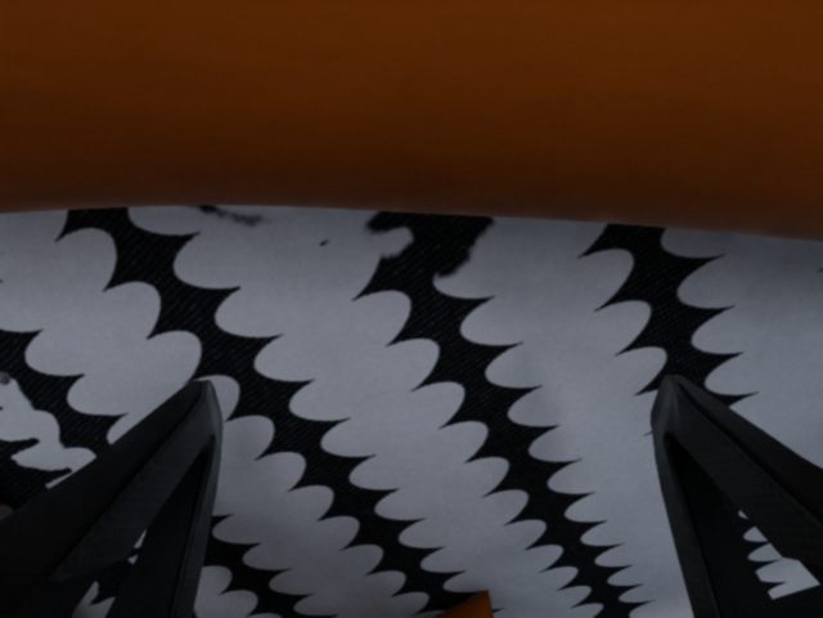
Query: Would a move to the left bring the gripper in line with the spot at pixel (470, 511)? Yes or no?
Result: no
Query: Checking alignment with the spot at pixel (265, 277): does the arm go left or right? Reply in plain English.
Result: My answer: left.
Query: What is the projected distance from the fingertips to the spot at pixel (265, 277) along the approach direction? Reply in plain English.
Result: Around 5.9 cm forward.
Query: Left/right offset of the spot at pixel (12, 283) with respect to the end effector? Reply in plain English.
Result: 13.1 cm left or so.
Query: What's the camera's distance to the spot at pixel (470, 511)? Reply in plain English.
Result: The spot at pixel (470, 511) sits about 24.6 cm away.
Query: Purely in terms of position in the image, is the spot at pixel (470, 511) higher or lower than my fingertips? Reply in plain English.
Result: The spot at pixel (470, 511) is lower in the image.
